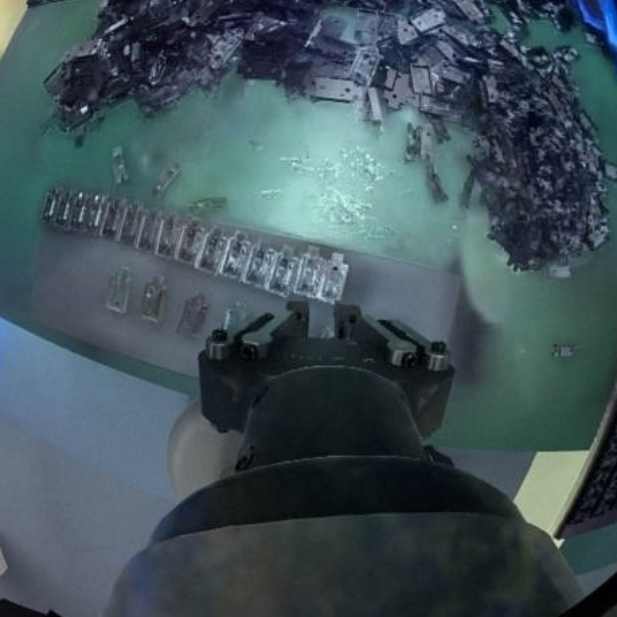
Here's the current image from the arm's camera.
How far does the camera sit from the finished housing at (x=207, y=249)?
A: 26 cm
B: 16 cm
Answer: A
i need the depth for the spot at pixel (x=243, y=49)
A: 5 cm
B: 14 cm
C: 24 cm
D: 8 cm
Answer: C
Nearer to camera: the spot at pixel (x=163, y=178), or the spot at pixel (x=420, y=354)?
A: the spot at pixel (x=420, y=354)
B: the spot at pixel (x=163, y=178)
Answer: A
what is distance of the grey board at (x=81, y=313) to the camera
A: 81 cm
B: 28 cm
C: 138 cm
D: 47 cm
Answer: B
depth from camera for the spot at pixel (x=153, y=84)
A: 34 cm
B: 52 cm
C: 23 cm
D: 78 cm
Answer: C
